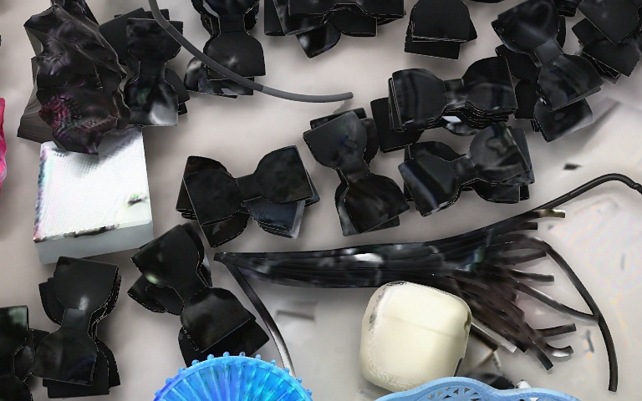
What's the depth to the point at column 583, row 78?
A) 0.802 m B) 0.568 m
A) 0.802 m
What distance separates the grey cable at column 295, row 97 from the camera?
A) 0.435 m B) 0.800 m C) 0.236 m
B) 0.800 m
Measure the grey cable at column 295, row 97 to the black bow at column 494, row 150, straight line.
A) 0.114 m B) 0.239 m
A) 0.114 m
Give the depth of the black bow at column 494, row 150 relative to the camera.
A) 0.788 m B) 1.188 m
A) 0.788 m
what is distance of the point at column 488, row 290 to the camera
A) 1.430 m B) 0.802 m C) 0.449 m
B) 0.802 m
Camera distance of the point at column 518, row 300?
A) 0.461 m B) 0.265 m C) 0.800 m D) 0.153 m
C) 0.800 m
